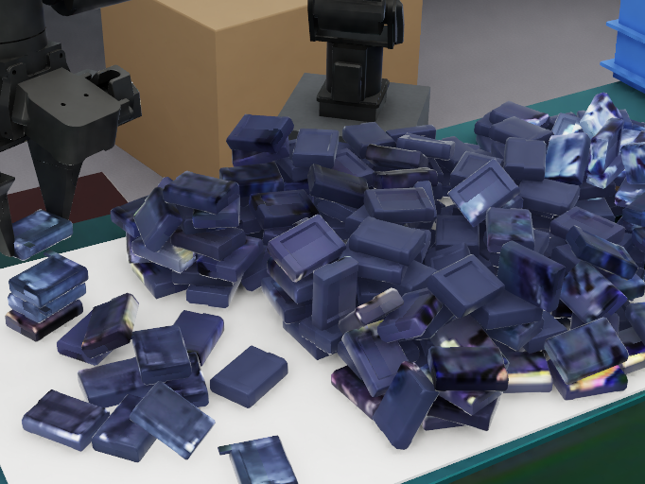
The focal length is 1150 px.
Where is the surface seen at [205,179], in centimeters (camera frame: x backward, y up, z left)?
(-86.5, 4.7, 8.8)

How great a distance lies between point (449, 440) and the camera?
2.492 feet

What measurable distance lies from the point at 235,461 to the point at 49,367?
178 mm

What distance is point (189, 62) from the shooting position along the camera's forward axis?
2.31 metres

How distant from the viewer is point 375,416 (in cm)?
76.4

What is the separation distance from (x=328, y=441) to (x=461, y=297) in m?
0.13

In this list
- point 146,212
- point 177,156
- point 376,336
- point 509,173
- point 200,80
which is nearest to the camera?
point 376,336

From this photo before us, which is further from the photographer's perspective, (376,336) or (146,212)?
(146,212)

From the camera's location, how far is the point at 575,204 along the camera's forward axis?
975 millimetres

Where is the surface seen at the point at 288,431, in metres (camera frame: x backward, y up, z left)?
(-0.765, -0.125, 0.022)

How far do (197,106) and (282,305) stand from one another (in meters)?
1.56

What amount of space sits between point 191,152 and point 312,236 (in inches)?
64.36

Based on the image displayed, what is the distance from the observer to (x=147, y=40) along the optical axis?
241.8 cm

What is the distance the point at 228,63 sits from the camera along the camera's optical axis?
7.413 feet

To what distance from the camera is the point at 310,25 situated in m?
1.12

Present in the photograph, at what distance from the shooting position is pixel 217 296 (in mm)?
874

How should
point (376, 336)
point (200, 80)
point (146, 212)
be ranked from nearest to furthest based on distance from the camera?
1. point (376, 336)
2. point (146, 212)
3. point (200, 80)

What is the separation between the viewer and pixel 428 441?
0.76m

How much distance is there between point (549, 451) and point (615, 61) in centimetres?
61.4

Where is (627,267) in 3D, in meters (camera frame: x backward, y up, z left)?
(-0.837, -0.019, -0.221)

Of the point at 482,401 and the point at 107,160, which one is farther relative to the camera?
the point at 107,160

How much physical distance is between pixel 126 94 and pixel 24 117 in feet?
0.23

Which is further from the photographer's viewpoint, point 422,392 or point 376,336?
point 376,336
